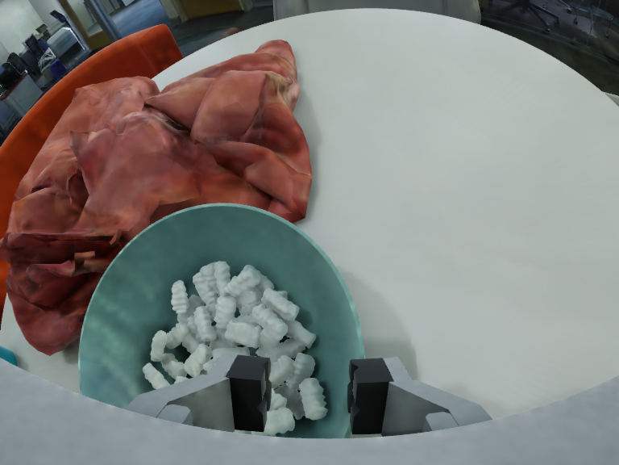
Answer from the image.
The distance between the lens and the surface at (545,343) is 15.0 centimetres.
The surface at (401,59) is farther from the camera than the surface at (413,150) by 6.9 centimetres.
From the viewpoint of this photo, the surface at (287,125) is 24.1 centimetres away.
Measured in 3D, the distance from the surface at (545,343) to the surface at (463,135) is 18.7 centimetres.
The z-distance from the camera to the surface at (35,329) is 17.6 centimetres.
